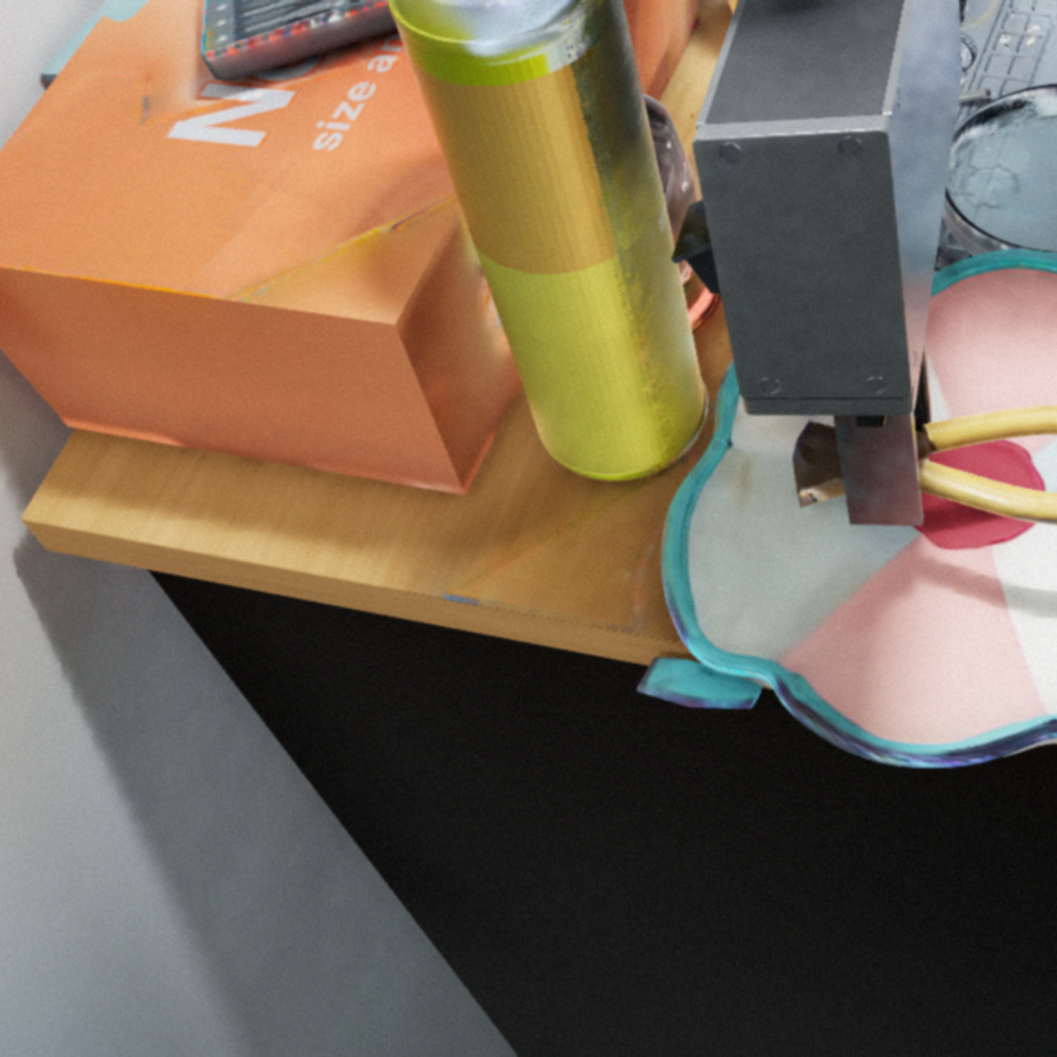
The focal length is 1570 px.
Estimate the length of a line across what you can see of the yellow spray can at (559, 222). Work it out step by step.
Physical size ≈ 6.4 cm
Opposite edges: (476, 252), (661, 187)
Size in pixels = √((661 - 476)² + (252 - 187)²) = 196 px
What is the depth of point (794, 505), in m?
0.56
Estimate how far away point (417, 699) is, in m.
0.74
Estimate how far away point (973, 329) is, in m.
0.58
